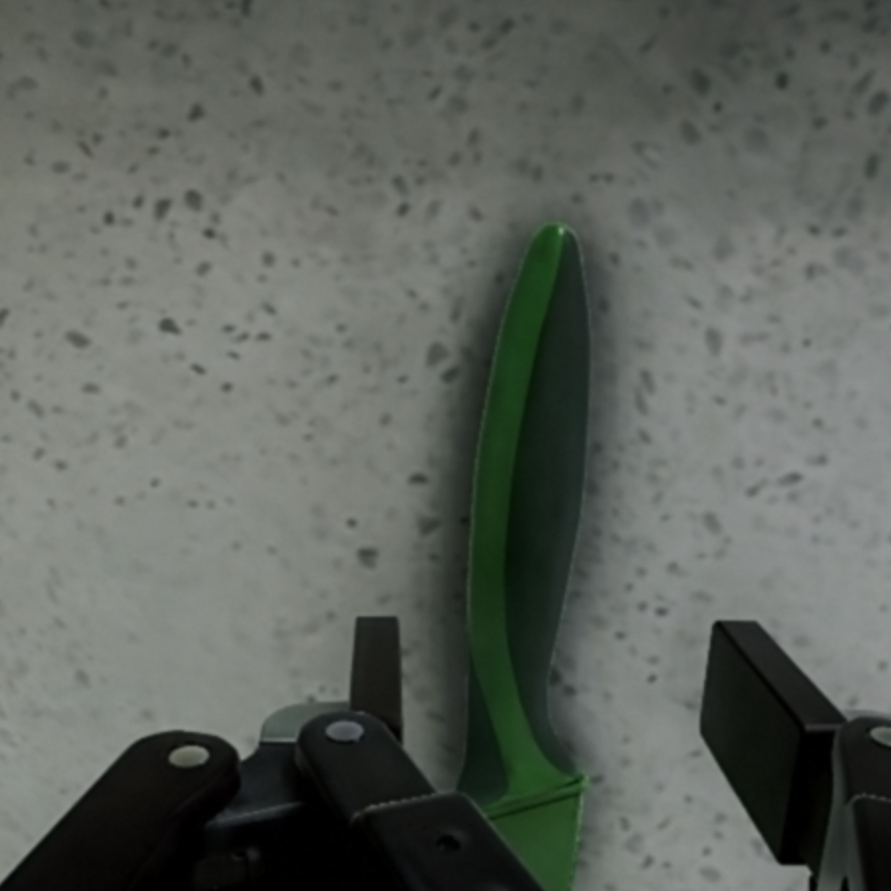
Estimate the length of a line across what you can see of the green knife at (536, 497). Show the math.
Physical size ≈ 11.4 cm
Opposite edges: (517, 801), (554, 223)
Apparent size = √((554 - 517)² + (801 - 223)²) = 579 px
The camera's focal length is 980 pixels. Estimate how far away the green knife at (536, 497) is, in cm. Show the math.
Depth = focal length × physical size / apparent size = 980 × 11.4 / 579 = 19.3 cm
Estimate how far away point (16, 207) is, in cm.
20.0
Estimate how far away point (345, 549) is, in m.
0.207
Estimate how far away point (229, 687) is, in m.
0.218
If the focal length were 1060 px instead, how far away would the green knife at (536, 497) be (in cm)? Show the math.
Depth = focal length × physical size / apparent size = 1060 × 11.4 / 579 = 20.9 cm
